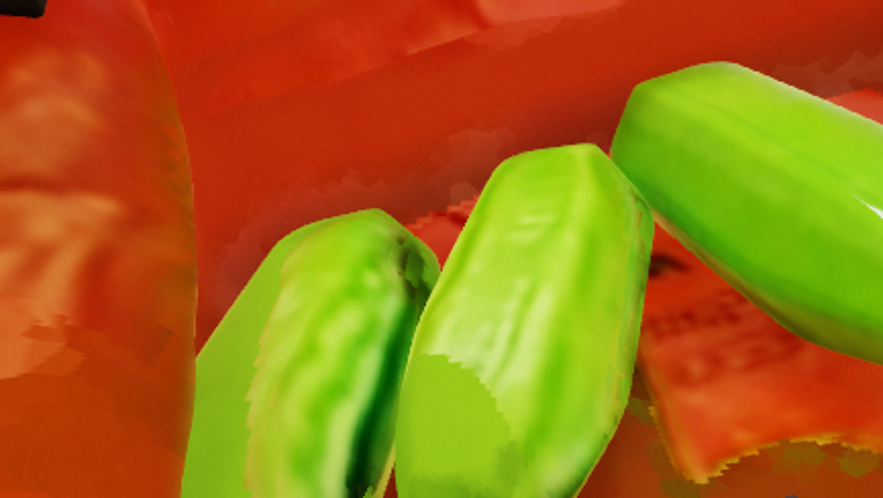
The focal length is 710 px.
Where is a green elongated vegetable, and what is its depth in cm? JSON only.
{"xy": [867, 284], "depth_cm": 12.9}
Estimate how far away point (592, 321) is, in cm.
13.3
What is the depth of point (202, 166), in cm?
18.8
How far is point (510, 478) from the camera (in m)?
0.112
